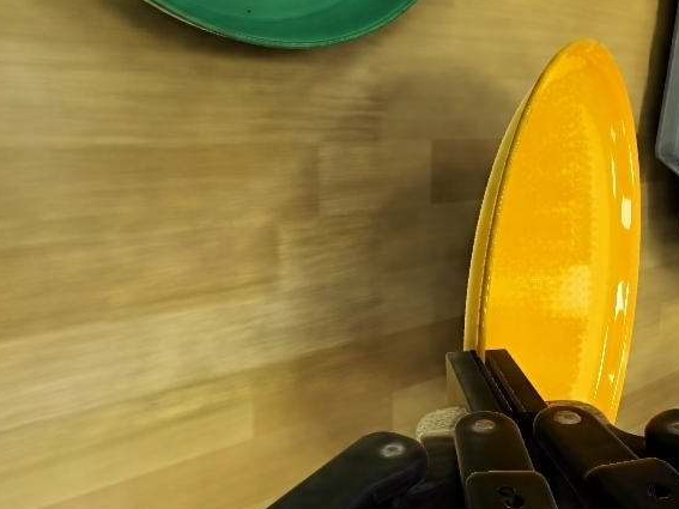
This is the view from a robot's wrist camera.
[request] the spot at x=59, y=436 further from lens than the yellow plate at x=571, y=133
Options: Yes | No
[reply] No
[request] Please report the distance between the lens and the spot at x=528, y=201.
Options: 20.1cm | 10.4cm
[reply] 20.1cm
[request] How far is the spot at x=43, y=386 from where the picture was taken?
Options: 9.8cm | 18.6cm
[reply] 18.6cm
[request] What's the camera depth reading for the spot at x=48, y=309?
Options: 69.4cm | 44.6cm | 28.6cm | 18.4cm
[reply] 18.4cm
